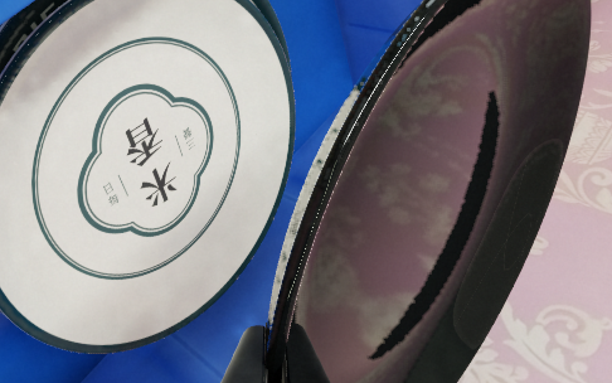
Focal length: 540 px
> How far is point x=423, y=302 from where the picture was taken in meters? Leave out the unit.
0.184
> Tell me: point x=37, y=13 or point x=146, y=214, which is nearer the camera?
point x=37, y=13
> Camera-to-white plate located at x=107, y=205 range in meters? Leave out the unit.
0.240
> Could you figure out which of point x=562, y=221 and point x=79, y=3 is farther away?
point x=562, y=221
> Tell me the distance between the camera and point x=500, y=130. [meters] Leave out the unit.
0.181
